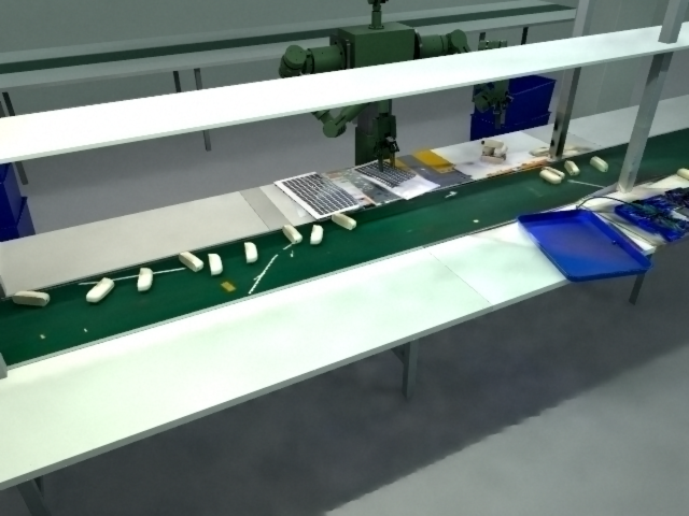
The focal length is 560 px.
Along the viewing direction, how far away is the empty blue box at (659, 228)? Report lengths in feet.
7.0 ft
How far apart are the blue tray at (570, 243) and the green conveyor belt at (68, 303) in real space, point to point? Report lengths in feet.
5.7 ft
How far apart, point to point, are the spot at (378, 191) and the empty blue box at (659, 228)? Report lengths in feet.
3.6 ft
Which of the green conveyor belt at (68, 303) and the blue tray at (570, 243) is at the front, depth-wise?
The green conveyor belt
